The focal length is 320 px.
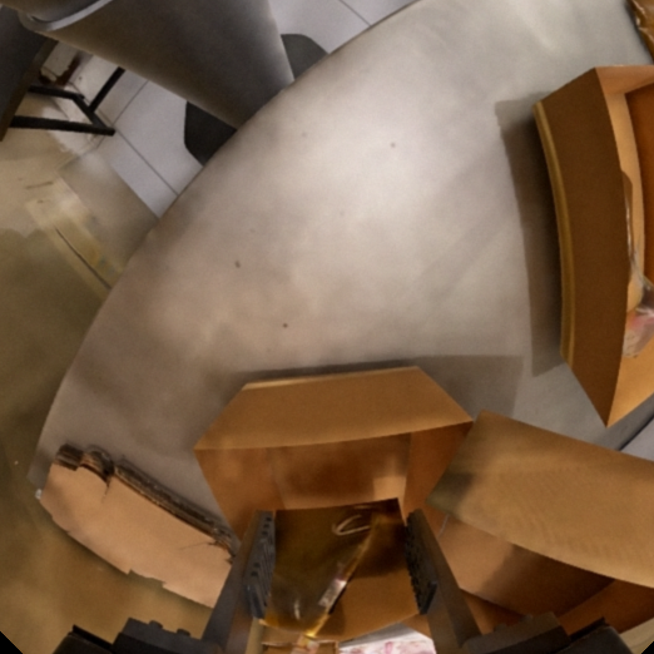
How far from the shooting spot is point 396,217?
11.6 centimetres

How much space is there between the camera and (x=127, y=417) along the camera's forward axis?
16.2 cm

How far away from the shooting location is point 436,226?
0.12 m

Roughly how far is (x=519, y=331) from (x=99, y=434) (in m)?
0.26

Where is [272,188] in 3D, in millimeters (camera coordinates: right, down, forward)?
(-21, -52, 111)

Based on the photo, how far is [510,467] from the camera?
71 millimetres

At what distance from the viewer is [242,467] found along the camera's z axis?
12.6 cm

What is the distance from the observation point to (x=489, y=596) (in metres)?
0.12

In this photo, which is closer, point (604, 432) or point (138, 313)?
point (138, 313)

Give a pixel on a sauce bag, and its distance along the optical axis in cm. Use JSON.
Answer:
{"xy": [341, 560], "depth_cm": 10.3}

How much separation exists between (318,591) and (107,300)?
163 millimetres

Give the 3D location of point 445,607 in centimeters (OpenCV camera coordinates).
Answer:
(3.3, 8.2, 6.2)

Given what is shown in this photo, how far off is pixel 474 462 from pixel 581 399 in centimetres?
15.5

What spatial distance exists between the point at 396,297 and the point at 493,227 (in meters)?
0.05

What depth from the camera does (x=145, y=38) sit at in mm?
138

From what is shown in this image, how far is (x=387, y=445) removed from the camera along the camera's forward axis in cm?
15.5

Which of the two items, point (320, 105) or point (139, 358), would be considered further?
point (139, 358)

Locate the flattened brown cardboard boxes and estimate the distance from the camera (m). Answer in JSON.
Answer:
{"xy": [88, 513], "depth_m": 0.191}
